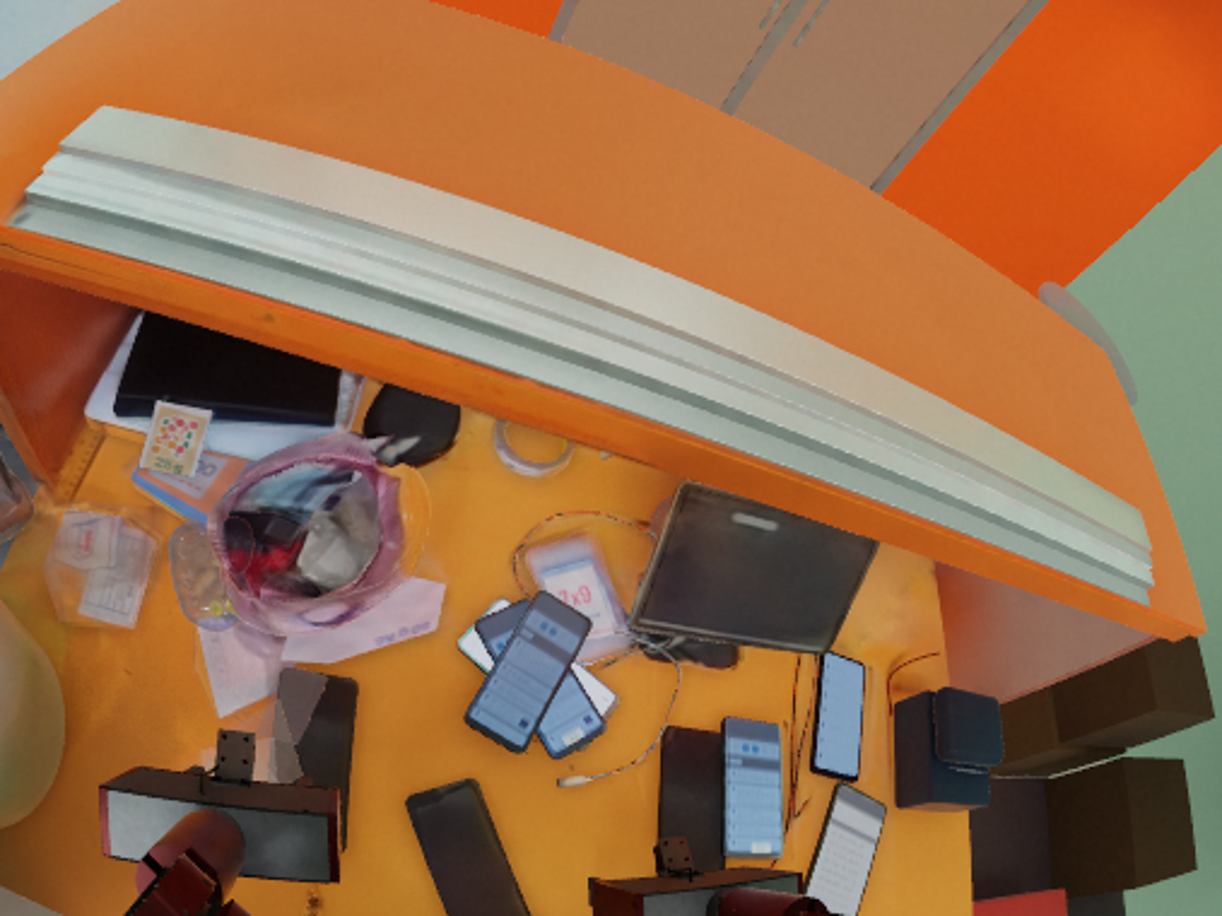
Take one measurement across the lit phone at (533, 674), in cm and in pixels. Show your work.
Actual size: about 6.8 cm
Opposite edges: (499, 654), (558, 688)
Size in the image = sqrt((558 - 499)^2 + (688 - 654)^2) = 68 px
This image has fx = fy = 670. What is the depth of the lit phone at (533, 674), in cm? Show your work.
Depth = focal length * actual size / size in the image = 670 * 6.8 / 68 = 67.0 cm
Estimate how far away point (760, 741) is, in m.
0.735
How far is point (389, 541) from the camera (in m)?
0.571
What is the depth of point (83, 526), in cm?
48.5
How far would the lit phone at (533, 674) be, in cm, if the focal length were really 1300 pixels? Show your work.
Depth = focal length * actual size / size in the image = 1300 * 6.8 / 68 = 130.0 cm
